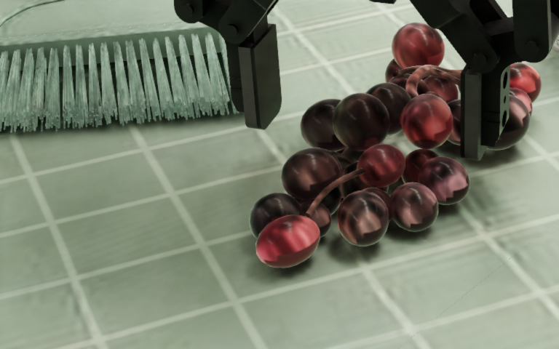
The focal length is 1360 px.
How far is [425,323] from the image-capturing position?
0.450 meters

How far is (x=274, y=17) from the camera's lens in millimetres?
662

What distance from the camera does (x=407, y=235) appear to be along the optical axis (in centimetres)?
49.4

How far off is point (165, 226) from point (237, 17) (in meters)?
0.083

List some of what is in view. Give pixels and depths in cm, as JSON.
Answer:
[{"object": "green hand brush", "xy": [115, 34], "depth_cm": 62.3}, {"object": "dark red grapes", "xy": [301, 221], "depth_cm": 47.4}]

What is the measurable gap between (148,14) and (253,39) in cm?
13.9

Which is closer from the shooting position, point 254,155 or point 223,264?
point 223,264

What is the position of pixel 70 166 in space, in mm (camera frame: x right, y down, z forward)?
(-85, -3, 552)

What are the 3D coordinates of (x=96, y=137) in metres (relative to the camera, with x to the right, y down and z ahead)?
(-0.077, -0.016, 0.572)

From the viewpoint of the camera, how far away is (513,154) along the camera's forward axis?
0.538m

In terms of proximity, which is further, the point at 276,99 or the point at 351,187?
the point at 276,99

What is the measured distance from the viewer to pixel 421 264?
0.478 metres

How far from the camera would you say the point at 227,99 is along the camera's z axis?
57.4 cm

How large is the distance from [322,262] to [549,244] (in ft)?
0.267

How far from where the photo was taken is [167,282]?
47.9 centimetres

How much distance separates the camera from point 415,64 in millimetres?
560

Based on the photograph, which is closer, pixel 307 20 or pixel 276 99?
pixel 276 99

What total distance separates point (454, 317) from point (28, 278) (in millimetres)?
153
